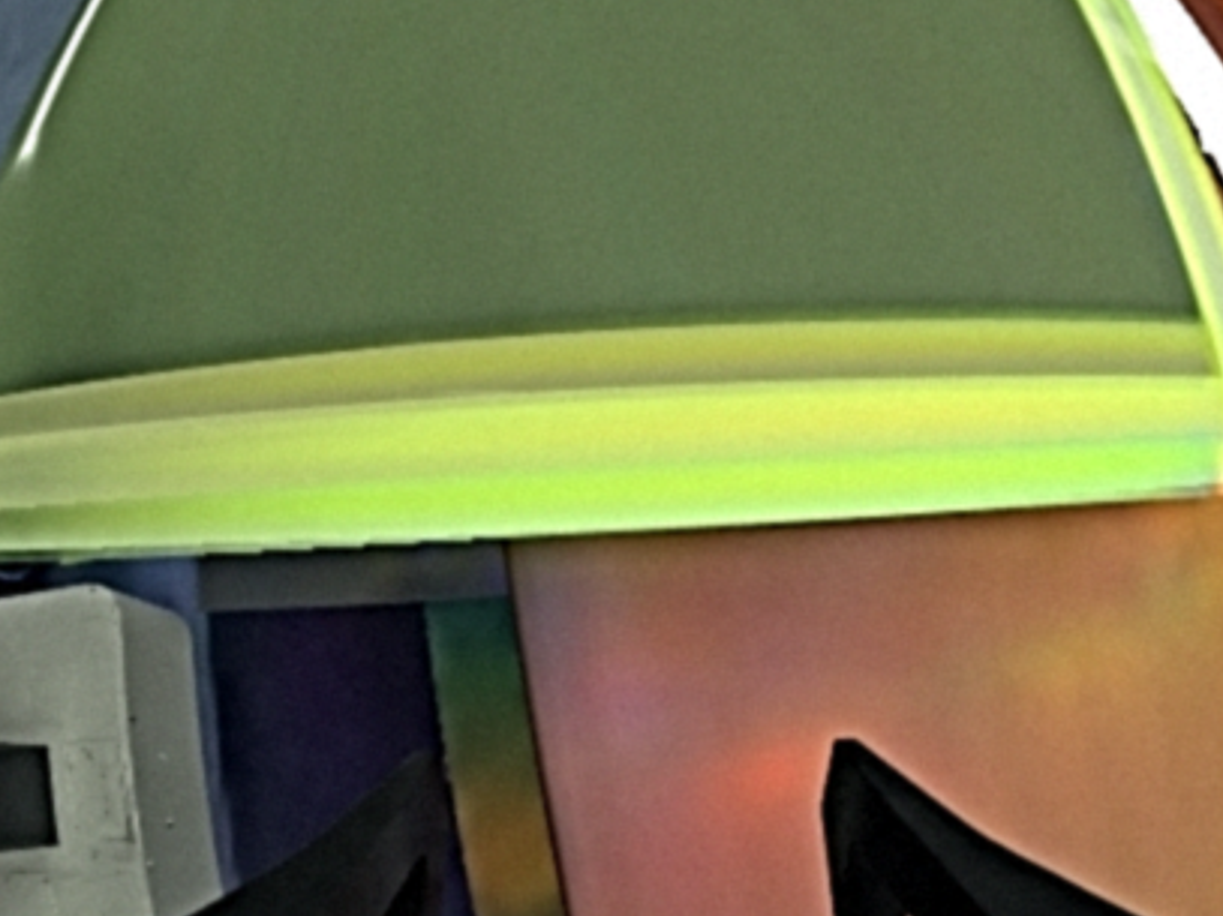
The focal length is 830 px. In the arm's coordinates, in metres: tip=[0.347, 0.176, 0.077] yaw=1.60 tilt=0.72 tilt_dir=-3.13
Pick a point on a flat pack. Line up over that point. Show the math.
Flat pack: pixel (674, 244)
Going straight down, the gripper lands at: (625, 764)
Error right in the image: about 0.009 m
Error up in the image: about 0.103 m
Image right, in the arm's axes = (cos(yaw), sin(yaw)) = (cos(1.60), sin(1.60)) = (-0.029, 1.000)
Image up, in the arm's axes = (-sin(yaw), cos(yaw)) = (-1.000, -0.029)
Move = error right * image right + error up * image up = 0.009 * (-0.029, 1.000) + 0.103 * (-1.000, -0.029) = (-0.103, 0.006) m
New position = tip + move = (0.347, 0.176) + (-0.103, 0.006) = (0.244, 0.182) m
Length of the move = sqrt((-0.103)^2 + 0.006^2) = 0.103 m
Lined up before the move (within 0.02 m)? 0.103 >= 0.02, so no
